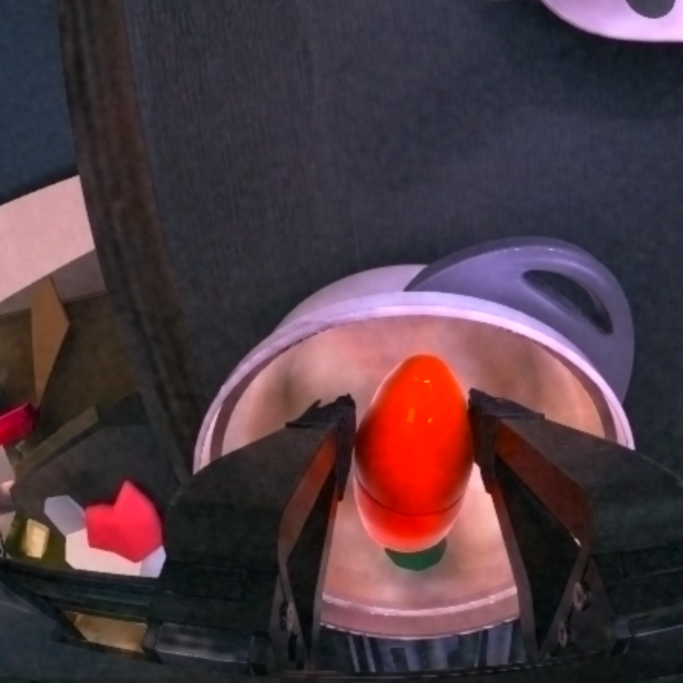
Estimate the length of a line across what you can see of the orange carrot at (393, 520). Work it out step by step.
True size ~ 2.8 cm
Edges: (359, 513), (448, 532)
Size in pixels = sqrt((448 - 359)**2 + (532 - 513)**2) = 91 px
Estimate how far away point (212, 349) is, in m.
0.168
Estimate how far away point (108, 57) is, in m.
0.126
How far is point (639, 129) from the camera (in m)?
0.134
